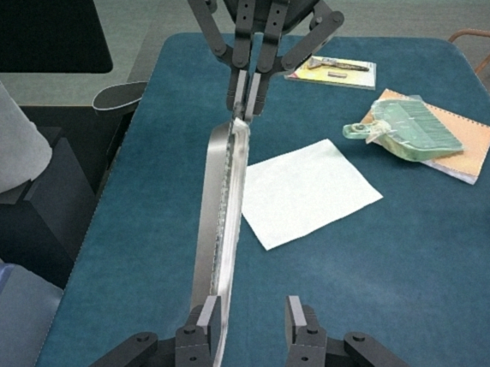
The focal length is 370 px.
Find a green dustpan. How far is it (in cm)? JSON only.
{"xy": [395, 123], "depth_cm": 62.9}
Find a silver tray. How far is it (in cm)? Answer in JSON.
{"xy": [220, 278], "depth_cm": 39.1}
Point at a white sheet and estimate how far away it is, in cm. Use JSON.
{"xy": [297, 204], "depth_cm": 56.2}
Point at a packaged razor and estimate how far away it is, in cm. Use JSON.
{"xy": [361, 73], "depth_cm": 79.9}
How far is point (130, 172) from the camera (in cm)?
60.4
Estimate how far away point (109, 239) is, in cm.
51.9
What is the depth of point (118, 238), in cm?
52.0
